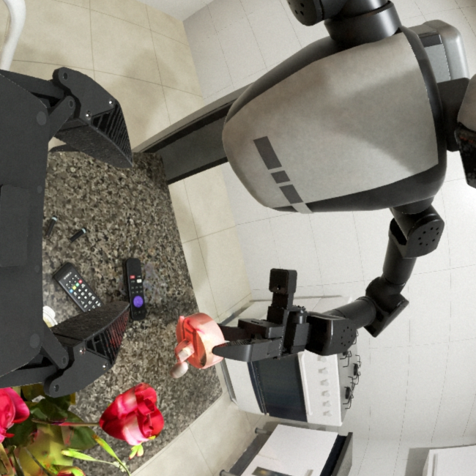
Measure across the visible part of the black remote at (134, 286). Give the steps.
Real size ≈ 13.5 cm
Edges: (131, 257), (138, 320)
Size in pixels = sqrt((138 - 131)^2 + (320 - 257)^2) = 63 px
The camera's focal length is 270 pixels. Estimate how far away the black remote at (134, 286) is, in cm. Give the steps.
Depth = focal length * real size / size in pixels = 270 * 13.5 / 63 = 57.9 cm
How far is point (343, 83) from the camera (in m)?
0.268
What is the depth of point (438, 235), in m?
0.428
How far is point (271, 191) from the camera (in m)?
0.437
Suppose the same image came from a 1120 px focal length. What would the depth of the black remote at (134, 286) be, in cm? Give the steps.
Depth = focal length * real size / size in pixels = 1120 * 13.5 / 63 = 240.0 cm
